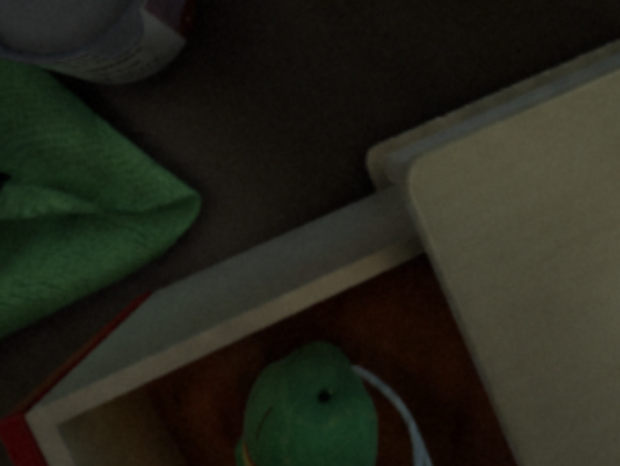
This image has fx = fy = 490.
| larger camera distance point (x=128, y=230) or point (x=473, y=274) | Point (x=128, y=230) |
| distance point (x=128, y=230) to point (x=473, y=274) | 149mm |
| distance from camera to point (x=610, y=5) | 195mm |
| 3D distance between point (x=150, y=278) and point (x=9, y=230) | 57mm |
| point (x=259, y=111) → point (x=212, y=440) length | 120mm |
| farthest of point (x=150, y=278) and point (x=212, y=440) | Point (x=150, y=278) |
